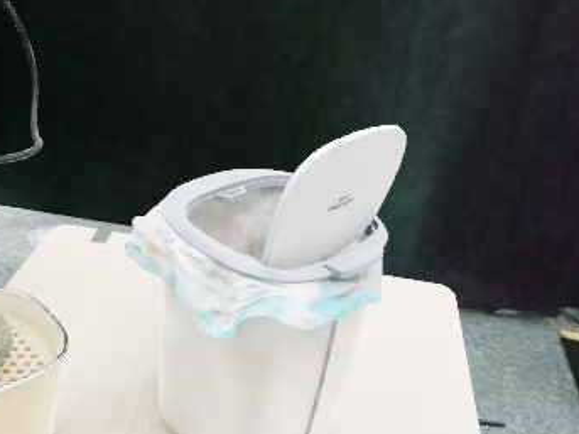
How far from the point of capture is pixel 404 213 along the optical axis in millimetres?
2116

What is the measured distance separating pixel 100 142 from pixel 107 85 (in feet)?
0.598

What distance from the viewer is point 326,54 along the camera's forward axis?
209.0 centimetres

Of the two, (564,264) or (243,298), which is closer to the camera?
(243,298)

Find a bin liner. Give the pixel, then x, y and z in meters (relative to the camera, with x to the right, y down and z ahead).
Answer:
(184, 267), at (-0.092, 0.044, 0.695)

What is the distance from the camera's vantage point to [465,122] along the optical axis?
1949 mm

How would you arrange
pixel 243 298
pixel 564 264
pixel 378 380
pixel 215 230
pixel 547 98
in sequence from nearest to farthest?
pixel 243 298, pixel 215 230, pixel 378 380, pixel 547 98, pixel 564 264

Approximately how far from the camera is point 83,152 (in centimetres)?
231.8

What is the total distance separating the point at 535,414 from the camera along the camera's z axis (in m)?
1.880

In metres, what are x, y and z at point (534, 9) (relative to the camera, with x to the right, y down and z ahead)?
(0.608, -0.516, 1.782)

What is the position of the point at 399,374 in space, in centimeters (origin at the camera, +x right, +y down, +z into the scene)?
(13.9, 19.7, 95.8)

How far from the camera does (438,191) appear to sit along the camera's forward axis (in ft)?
6.777

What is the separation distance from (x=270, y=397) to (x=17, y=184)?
186.3 cm

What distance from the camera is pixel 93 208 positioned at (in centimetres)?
240.5

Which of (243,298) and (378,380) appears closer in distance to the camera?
(243,298)

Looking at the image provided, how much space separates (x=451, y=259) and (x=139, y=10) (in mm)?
1120

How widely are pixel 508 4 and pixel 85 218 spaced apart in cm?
143.1

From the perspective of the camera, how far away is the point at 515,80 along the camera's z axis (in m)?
1.872
